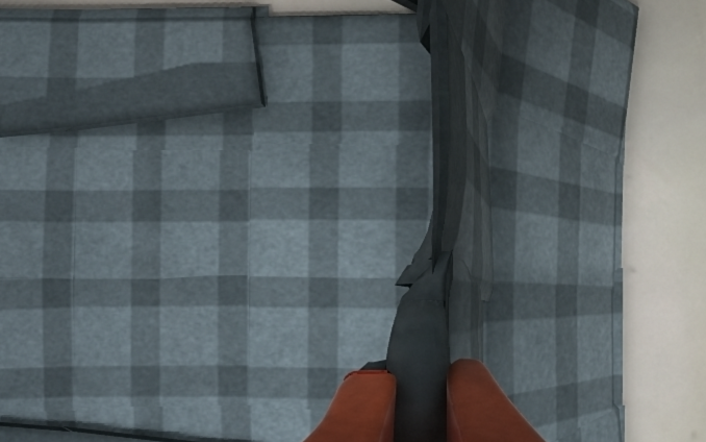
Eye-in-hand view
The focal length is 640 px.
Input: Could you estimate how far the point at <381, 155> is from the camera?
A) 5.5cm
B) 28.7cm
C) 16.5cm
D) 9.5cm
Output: B
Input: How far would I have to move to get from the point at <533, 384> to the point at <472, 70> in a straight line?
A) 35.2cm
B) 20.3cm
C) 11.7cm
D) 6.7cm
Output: C
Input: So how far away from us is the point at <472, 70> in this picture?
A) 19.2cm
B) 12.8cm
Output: A
